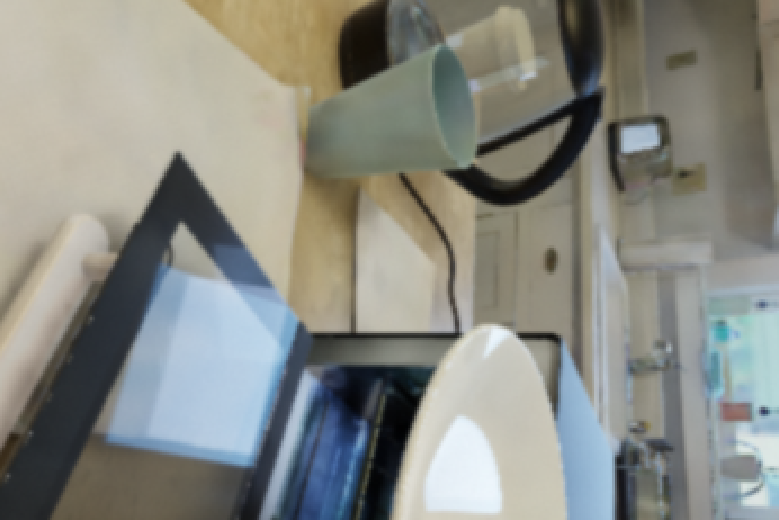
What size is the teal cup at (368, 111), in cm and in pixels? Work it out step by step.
Actual span ≈ 13.2 cm
Endpoints: (308, 116), (474, 104)
Apparent span = √((474 − 308)² + (116 − 104)²) = 166 px
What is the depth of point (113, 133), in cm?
33.0
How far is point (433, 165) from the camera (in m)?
0.452
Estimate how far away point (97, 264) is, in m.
0.269
